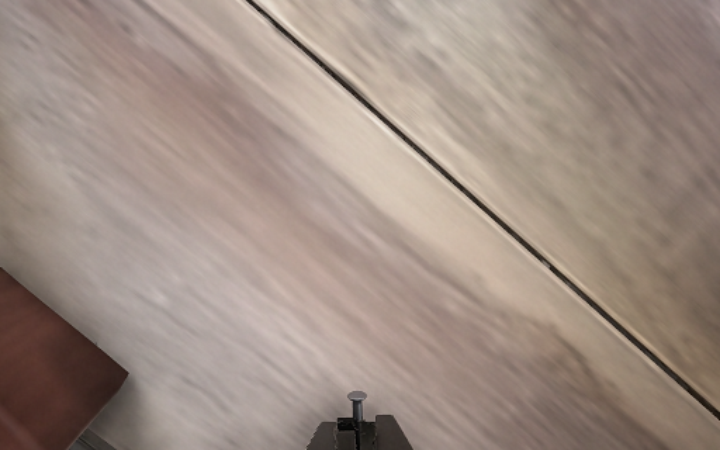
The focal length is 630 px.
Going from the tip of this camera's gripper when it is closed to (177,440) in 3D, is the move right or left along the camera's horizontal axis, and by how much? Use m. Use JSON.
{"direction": "left", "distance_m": 0.030}

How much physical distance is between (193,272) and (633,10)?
3.02 inches

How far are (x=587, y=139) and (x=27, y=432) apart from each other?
0.279ft

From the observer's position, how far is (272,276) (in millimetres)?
98

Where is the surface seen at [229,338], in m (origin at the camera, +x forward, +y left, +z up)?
(0.099, 0.021, -0.018)

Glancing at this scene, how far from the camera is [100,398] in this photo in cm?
8.9

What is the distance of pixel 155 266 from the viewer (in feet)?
0.32

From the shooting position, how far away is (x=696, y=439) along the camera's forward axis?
4.06 inches

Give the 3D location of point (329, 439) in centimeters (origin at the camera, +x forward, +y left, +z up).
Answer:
(8.7, 0.4, -3.0)

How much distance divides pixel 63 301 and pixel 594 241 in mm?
83

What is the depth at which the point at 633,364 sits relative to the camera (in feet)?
0.33

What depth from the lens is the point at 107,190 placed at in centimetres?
9.5

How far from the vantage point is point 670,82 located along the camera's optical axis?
9.3 cm

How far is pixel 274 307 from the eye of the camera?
0.323 feet

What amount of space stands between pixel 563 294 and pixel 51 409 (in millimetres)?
75

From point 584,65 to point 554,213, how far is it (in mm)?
22

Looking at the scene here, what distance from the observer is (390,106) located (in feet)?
0.31

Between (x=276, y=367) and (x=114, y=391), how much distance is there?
24 millimetres

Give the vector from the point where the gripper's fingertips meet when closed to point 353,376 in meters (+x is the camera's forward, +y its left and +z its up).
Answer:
(0.006, 0.001, 0.010)

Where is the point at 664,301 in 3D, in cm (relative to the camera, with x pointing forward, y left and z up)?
(9.9, -4.8, -1.2)

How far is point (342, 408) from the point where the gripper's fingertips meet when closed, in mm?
8
